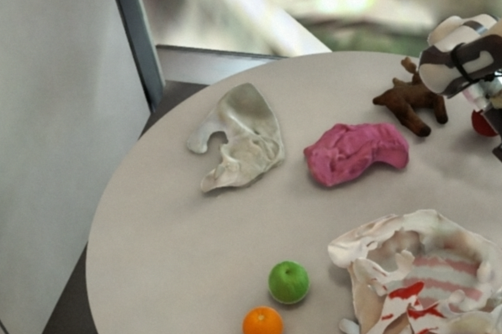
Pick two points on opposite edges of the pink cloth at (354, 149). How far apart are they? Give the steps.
Physical size: about 21.0 cm
Edges: (307, 161), (403, 137)
Size in the image = sqrt((403 - 307)^2 + (161 - 137)^2) = 99 px
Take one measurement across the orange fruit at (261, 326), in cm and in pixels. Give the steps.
Physical size: about 7.3 cm
Edges: (242, 326), (283, 326)
Size in the image = 283 - 242 = 41 px
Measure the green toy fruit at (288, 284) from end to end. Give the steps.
Physical size: about 7.8 cm
Edges: (288, 260), (288, 303)
Size in the image = 303 - 260 = 43 px
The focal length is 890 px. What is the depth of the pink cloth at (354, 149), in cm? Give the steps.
Depth = focal length * physical size / size in the image = 890 * 21.0 / 99 = 188.8 cm
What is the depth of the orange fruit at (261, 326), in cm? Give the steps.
Depth = focal length * physical size / size in the image = 890 * 7.3 / 41 = 158.5 cm
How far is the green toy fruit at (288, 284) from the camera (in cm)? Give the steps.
Depth = focal length * physical size / size in the image = 890 * 7.8 / 43 = 161.4 cm
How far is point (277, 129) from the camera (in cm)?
194.7
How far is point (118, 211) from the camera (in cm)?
185.3
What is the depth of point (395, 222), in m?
1.563
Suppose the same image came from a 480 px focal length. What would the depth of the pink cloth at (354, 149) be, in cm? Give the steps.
Depth = focal length * physical size / size in the image = 480 * 21.0 / 99 = 101.8 cm
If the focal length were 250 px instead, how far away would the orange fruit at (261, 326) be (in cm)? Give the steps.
Depth = focal length * physical size / size in the image = 250 * 7.3 / 41 = 44.5 cm
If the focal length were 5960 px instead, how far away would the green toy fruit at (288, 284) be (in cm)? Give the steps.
Depth = focal length * physical size / size in the image = 5960 * 7.8 / 43 = 1081.1 cm
